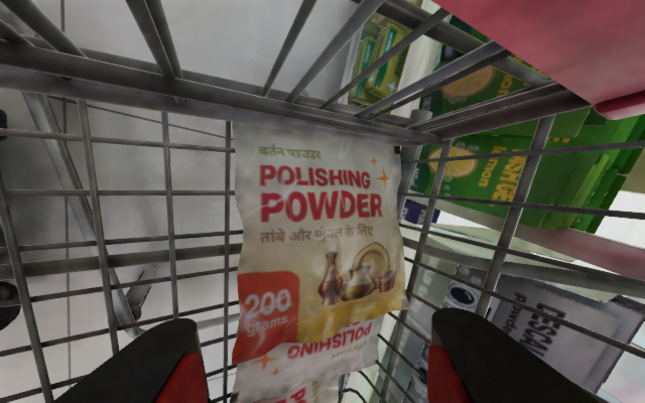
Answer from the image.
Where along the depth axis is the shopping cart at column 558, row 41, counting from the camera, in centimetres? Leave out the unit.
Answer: 3.6
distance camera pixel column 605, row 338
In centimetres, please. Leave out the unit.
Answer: 8.6
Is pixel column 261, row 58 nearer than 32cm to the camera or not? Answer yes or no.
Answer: No.
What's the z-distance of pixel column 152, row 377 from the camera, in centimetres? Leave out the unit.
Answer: 7.3
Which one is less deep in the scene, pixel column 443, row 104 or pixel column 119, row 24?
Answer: pixel column 443, row 104
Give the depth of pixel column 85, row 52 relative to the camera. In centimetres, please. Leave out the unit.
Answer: 8.0
